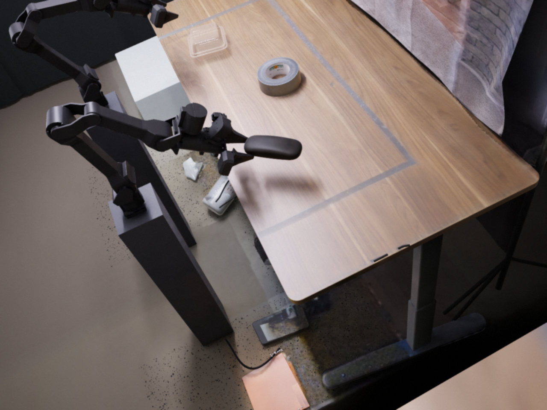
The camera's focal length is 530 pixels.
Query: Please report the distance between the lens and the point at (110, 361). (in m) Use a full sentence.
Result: The distance between the lens and the point at (110, 361) is 2.26m.
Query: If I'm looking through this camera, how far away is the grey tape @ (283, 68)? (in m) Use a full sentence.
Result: Seen from the camera, the grey tape @ (283, 68) lies at a depth of 1.79m.
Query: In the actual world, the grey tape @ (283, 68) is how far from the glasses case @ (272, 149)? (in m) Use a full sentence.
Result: The glasses case @ (272, 149) lies at a distance from the grey tape @ (283, 68) of about 0.47m.
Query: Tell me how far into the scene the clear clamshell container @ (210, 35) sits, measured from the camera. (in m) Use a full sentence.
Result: In this image, the depth of the clear clamshell container @ (210, 35) is roughly 1.89m.
